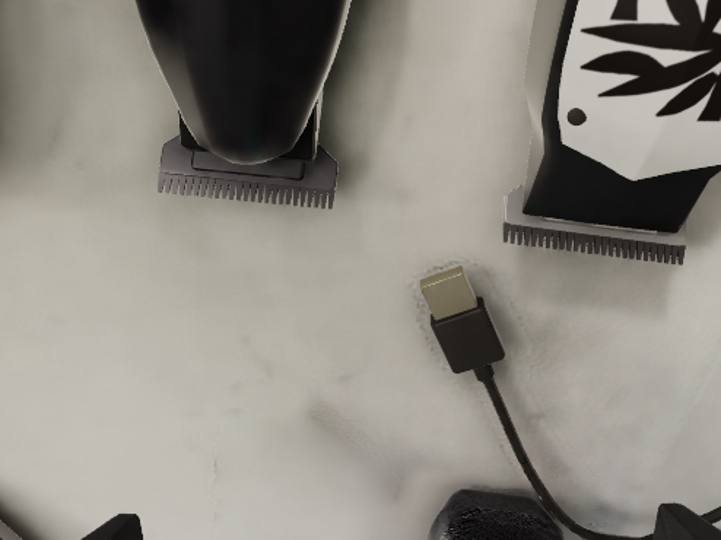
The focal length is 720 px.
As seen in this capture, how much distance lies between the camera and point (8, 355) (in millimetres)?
212

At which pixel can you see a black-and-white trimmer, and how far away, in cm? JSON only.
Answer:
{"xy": [651, 97], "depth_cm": 12.5}

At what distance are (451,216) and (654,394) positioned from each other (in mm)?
86

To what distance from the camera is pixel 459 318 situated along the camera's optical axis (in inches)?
7.46

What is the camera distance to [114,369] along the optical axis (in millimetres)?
213

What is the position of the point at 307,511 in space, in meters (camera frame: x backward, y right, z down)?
(-0.246, -0.018, 0.082)

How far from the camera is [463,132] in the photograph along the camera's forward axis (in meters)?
0.168

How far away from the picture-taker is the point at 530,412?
21.6 cm

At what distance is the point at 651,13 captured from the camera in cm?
11.7

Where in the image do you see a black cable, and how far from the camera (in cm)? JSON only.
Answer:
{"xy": [457, 333], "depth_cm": 19.2}

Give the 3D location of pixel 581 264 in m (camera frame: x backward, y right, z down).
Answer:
(-0.186, 0.058, -0.001)

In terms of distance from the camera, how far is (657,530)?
102 millimetres

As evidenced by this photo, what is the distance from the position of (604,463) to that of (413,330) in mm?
81

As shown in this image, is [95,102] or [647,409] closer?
[95,102]

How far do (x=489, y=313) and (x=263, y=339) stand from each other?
0.209 feet

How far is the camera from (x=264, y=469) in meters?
0.235

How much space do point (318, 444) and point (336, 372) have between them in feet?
0.101

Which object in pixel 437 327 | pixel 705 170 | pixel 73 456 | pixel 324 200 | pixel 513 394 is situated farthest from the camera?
pixel 73 456

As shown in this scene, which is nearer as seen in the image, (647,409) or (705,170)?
(705,170)
